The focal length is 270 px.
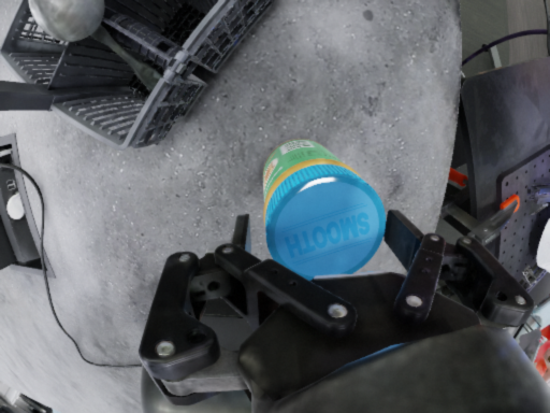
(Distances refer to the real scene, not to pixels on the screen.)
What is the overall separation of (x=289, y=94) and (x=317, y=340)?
0.729 feet

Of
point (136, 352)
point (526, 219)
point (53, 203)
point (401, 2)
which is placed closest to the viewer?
point (401, 2)

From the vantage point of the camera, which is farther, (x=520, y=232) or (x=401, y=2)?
(x=520, y=232)

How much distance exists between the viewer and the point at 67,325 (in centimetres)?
35.3

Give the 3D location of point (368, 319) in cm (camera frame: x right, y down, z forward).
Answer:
(2.9, 3.5, 7.4)

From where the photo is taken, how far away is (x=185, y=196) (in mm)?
271

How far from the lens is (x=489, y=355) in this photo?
3.0cm

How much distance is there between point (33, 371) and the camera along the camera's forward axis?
45.2 centimetres

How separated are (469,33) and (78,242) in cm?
183.0

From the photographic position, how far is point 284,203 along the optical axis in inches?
5.51

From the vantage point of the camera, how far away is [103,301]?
327mm

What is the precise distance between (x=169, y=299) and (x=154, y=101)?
10.4cm

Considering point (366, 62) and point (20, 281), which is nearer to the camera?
point (366, 62)

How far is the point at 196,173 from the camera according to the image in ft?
0.861

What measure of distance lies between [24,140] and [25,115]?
0.033 m

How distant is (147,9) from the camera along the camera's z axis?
148mm

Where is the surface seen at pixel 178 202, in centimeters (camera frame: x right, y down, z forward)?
(-10.4, -0.4, 27.3)
